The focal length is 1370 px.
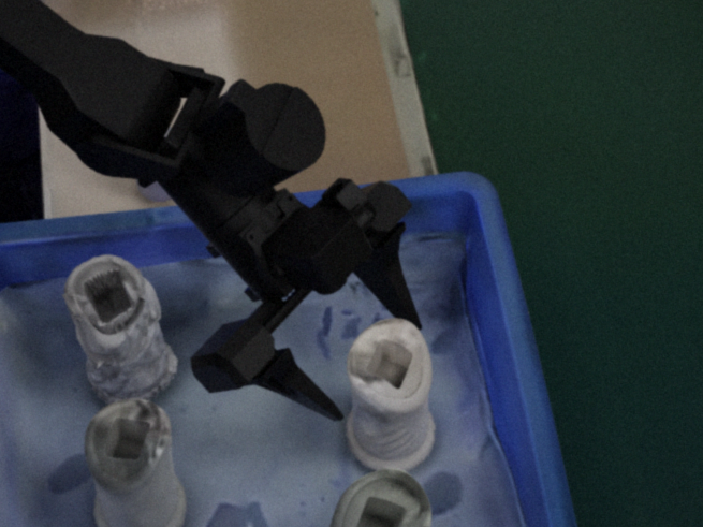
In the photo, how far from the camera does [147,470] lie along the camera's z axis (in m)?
0.88

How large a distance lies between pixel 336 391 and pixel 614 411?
0.22 m

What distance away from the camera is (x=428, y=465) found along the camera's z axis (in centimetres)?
102.0

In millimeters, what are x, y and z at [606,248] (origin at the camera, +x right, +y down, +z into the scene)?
(215, -13, 1152)

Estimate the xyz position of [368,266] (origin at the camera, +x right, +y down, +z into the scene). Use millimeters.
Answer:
(12, 2, 967)

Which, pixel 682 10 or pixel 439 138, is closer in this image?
pixel 439 138

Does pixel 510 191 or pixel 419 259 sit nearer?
pixel 419 259

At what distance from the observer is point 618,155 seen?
47.31 inches

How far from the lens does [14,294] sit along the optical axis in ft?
3.46

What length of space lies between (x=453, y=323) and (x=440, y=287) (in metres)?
0.04

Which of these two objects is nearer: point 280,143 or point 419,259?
point 280,143

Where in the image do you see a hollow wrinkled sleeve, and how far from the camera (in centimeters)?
[117, 335], 93.2 centimeters

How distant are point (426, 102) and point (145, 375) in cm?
38.6

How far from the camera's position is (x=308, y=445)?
102.8 centimetres

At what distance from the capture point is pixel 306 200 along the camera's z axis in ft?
3.40

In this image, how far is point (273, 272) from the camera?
0.89 metres

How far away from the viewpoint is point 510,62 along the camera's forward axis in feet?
4.11

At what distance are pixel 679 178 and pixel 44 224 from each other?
21.38 inches
